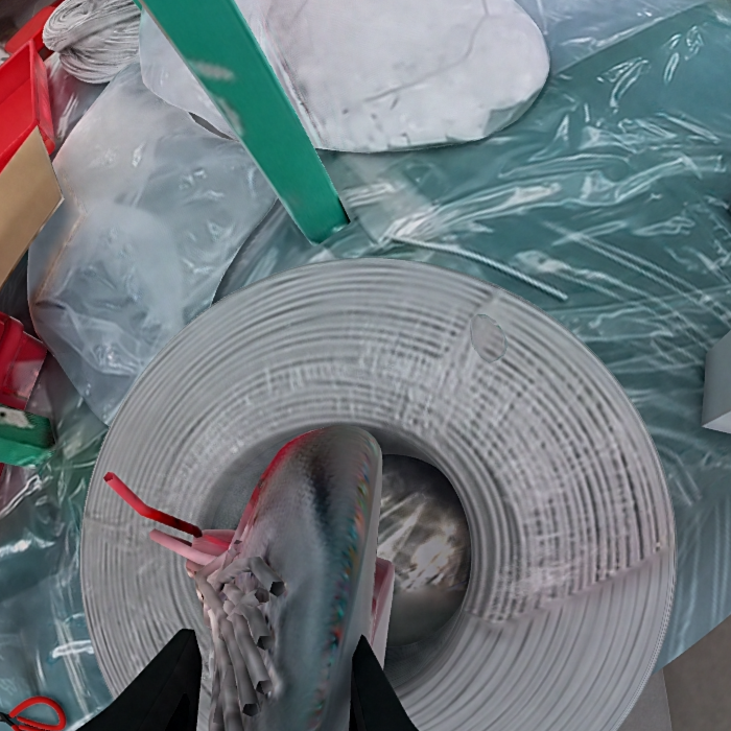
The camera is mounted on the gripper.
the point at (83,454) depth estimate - 421 millimeters.
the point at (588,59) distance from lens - 428 millimeters.
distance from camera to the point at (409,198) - 421 millimeters.
